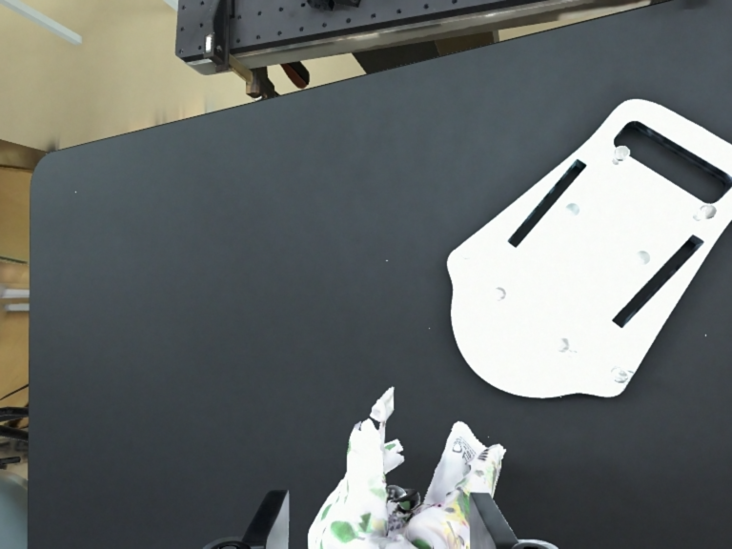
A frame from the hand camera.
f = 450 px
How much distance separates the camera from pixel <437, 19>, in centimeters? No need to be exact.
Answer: Somewhere near 49 cm.
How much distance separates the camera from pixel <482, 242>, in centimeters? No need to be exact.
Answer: Somewhere near 43 cm.
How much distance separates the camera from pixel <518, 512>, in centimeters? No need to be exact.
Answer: Somewhere near 42 cm.
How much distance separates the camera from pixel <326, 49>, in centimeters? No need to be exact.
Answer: Somewhere near 55 cm.
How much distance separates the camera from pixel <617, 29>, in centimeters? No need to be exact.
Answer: Somewhere near 41 cm.
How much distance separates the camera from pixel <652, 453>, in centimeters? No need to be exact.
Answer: Somewhere near 39 cm.
